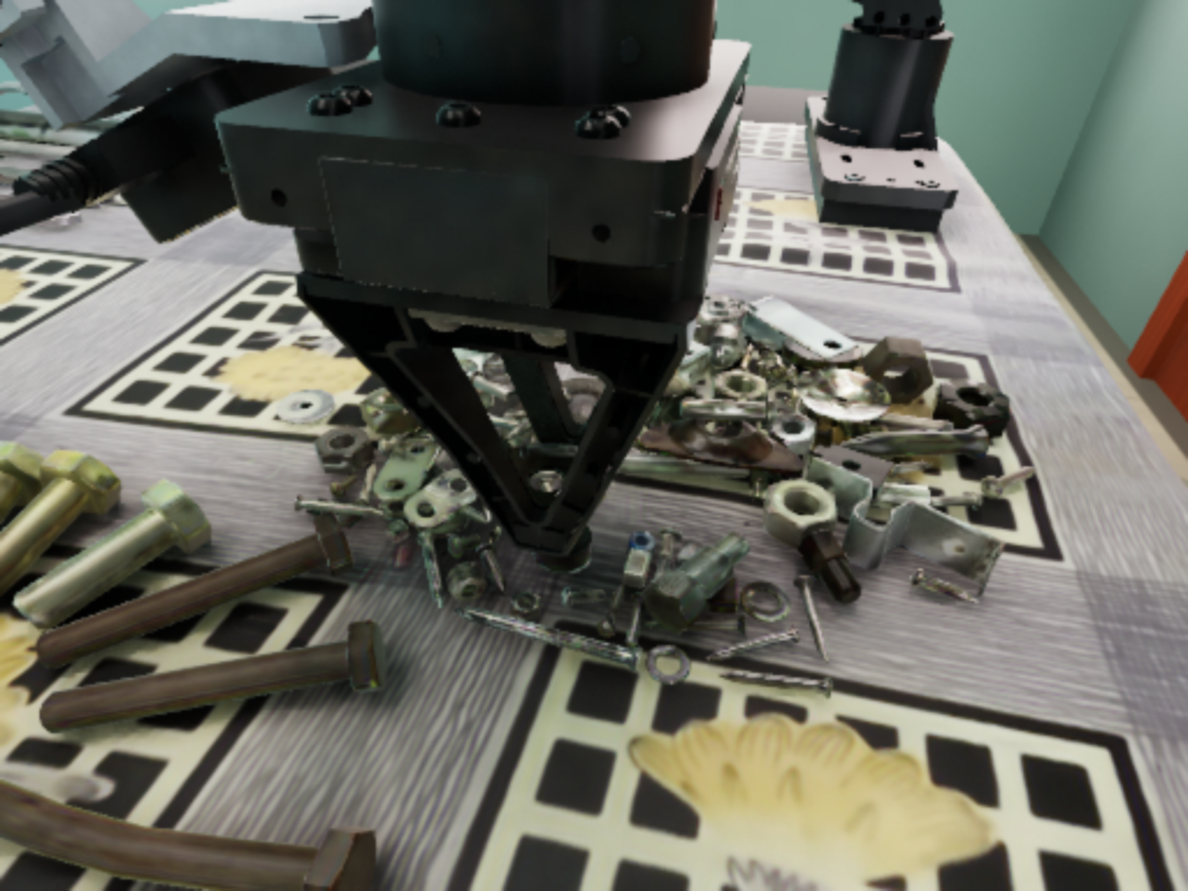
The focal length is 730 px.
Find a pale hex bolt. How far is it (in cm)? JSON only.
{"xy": [140, 544], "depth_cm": 19.1}
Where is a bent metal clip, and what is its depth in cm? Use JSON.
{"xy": [936, 539], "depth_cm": 20.3}
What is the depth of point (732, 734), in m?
0.166
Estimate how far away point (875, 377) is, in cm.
26.5
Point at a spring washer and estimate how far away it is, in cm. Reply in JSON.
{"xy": [783, 609], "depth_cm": 19.2}
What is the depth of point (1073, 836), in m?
0.150
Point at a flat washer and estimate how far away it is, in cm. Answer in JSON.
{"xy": [323, 409], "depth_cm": 25.7}
